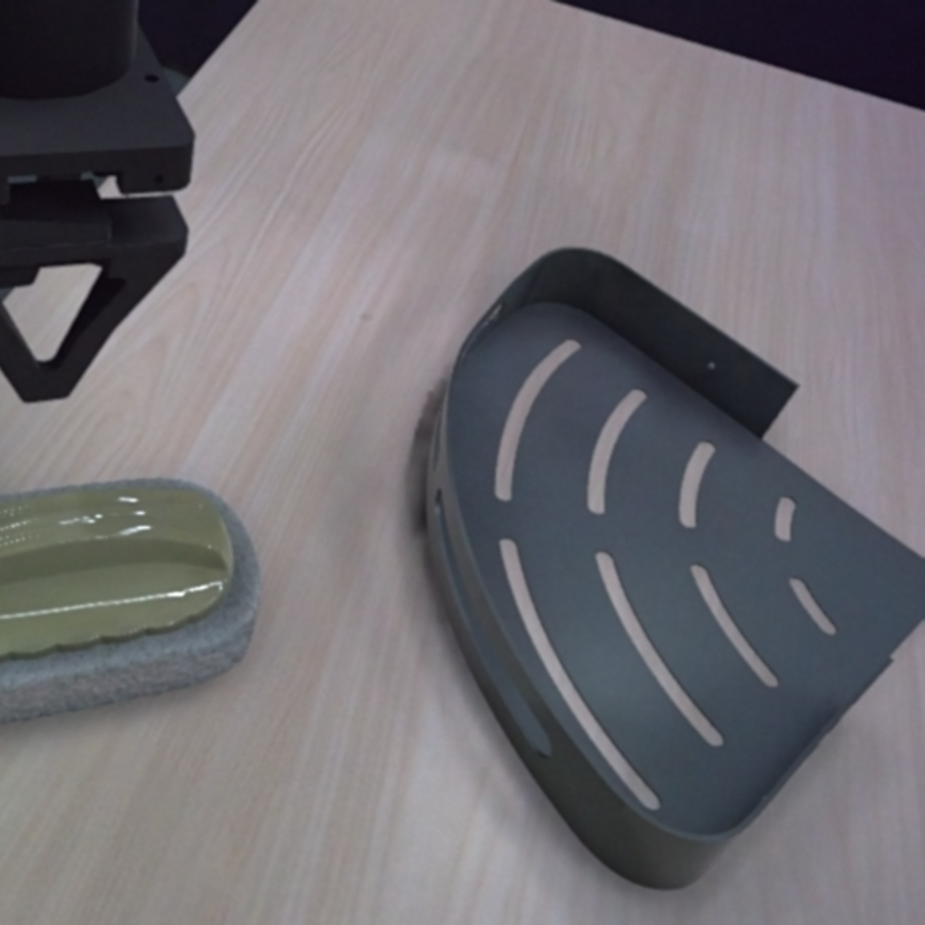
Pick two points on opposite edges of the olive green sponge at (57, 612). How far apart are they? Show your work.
True size ≈ 8.0 cm
Edge pixels: (35, 489), (76, 711)
Size in the image = √((76 - 35)² + (711 - 489)²) = 226 px
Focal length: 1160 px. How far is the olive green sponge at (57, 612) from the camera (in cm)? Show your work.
Distance = focal length · true size / size in the image = 1160 · 8.0 / 226 = 41.1 cm
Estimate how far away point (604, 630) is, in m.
0.436
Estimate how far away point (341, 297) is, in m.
0.551
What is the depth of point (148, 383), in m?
0.490
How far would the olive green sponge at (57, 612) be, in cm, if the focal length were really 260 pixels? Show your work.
Distance = focal length · true size / size in the image = 260 · 8.0 / 226 = 9.2 cm
